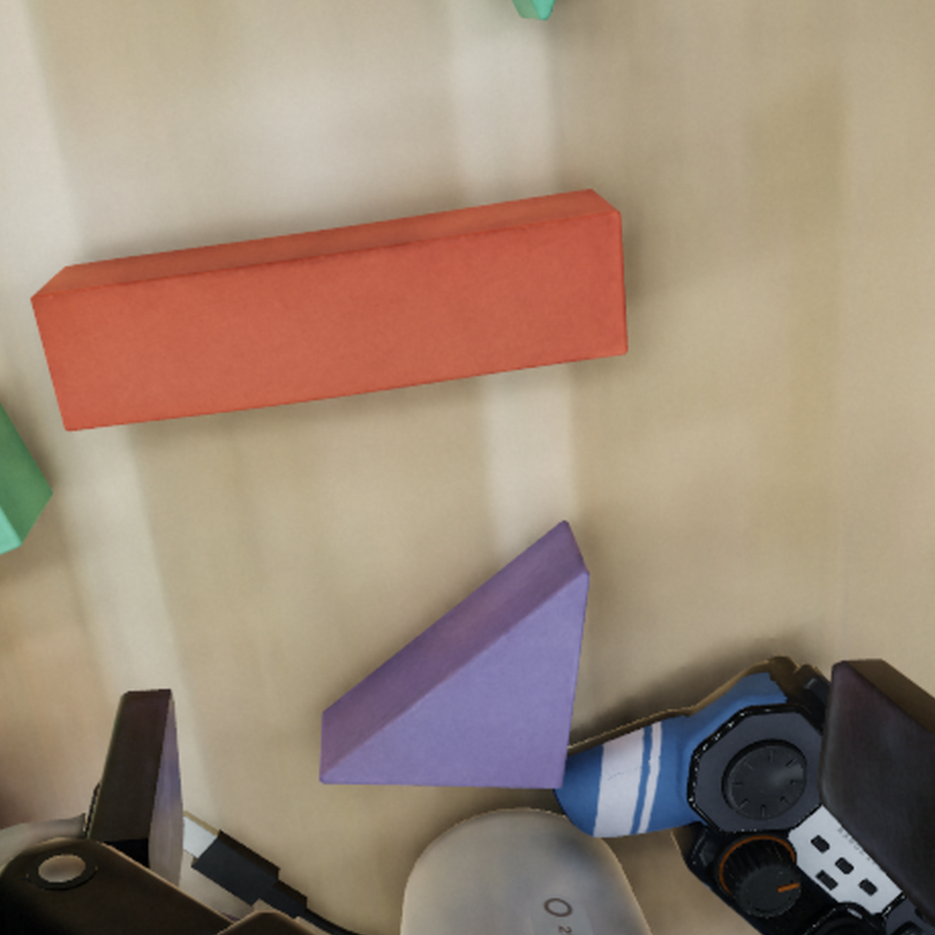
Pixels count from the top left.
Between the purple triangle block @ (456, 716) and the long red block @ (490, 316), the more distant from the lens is the purple triangle block.
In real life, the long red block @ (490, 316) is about 14.8 cm long.
